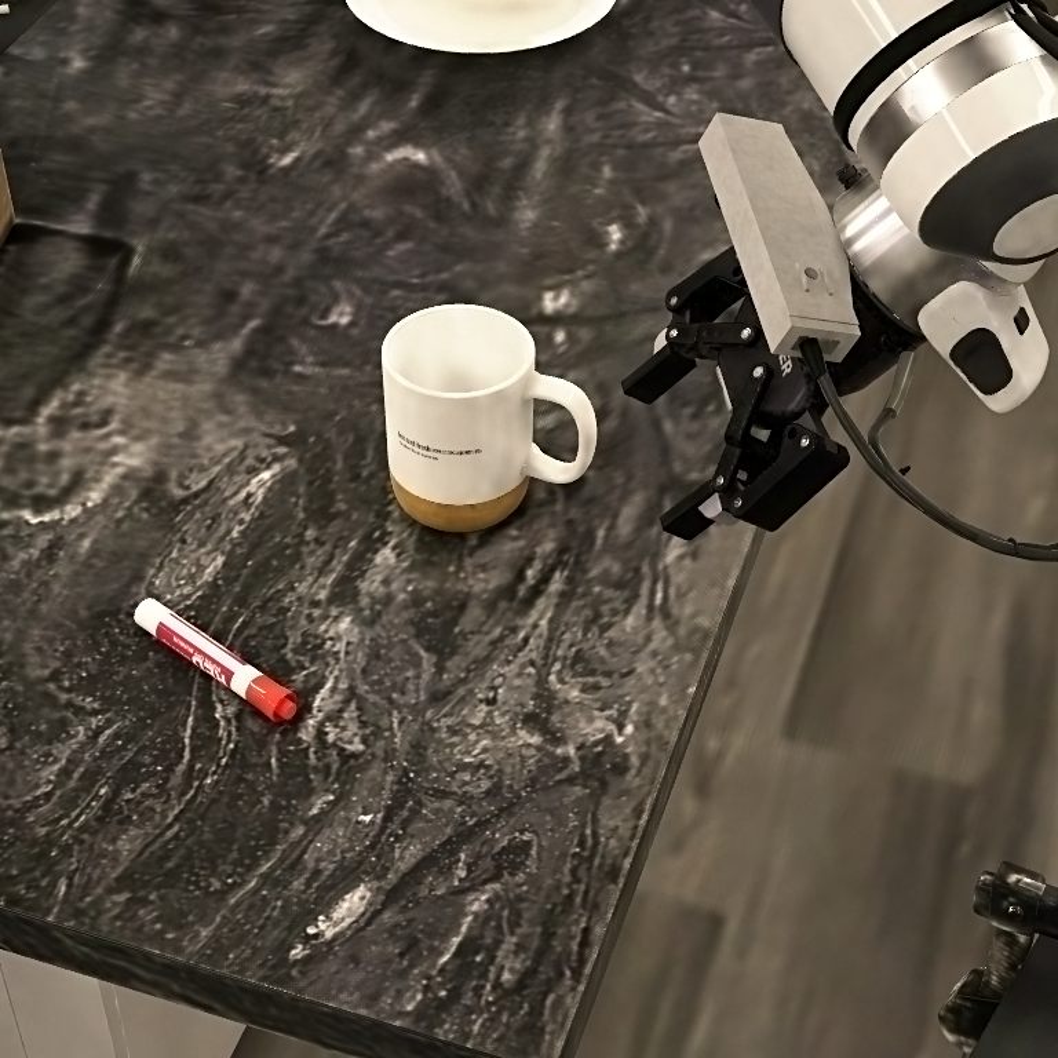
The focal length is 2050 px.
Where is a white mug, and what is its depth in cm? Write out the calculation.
Location: (467, 429)
Edge pixels: (483, 306), (497, 521)
Apparent span = √((497 − 483)² + (521 − 306)²) = 215 px
Actual span ≈ 12.9 cm
Depth = focal length × actual span ÷ apparent span = 2050 × 12.9 ÷ 215 = 123.0 cm
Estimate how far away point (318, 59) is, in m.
1.647
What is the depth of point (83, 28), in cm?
168.3
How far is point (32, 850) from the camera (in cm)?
105.9
